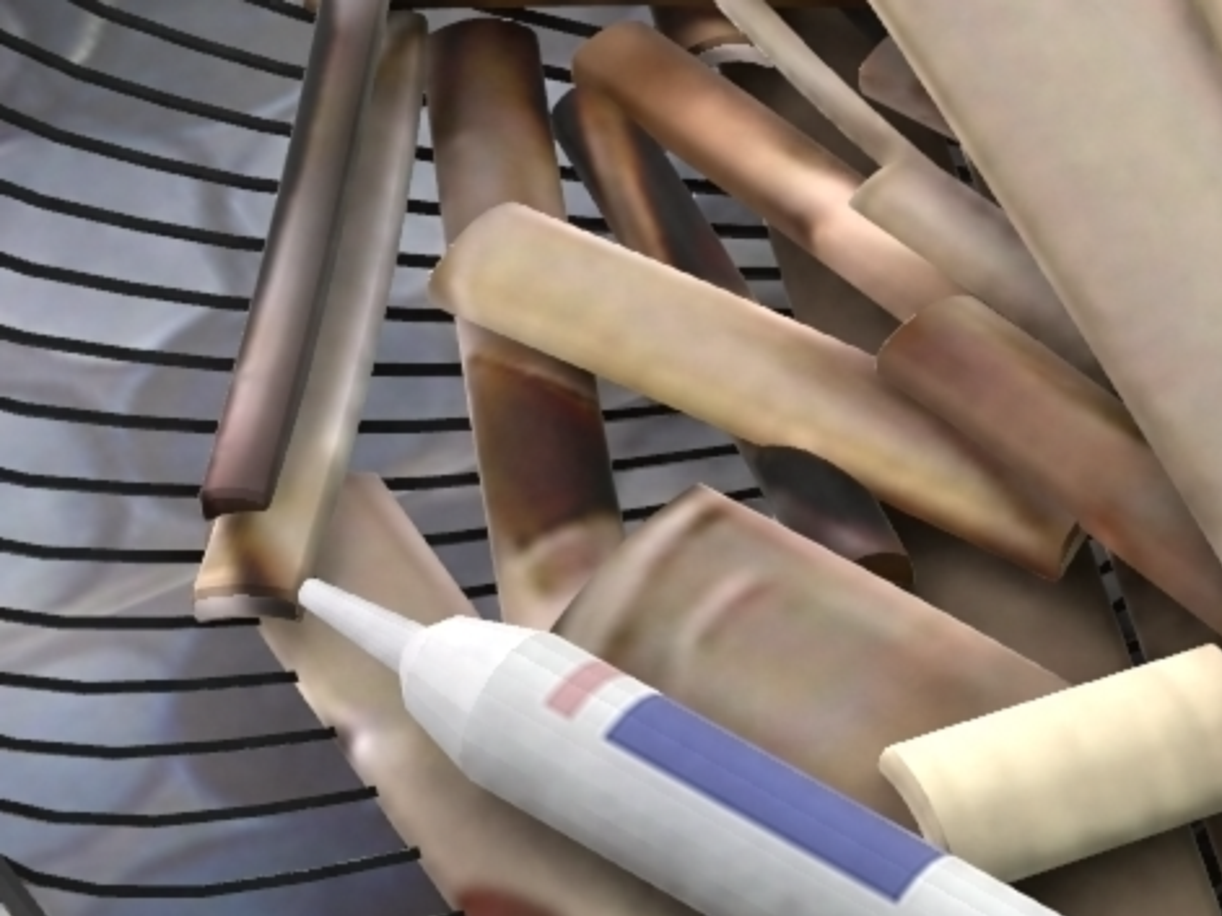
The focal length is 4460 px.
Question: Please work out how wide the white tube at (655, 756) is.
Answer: 1.8 centimetres

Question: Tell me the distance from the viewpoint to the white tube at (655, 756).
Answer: 46.1 centimetres

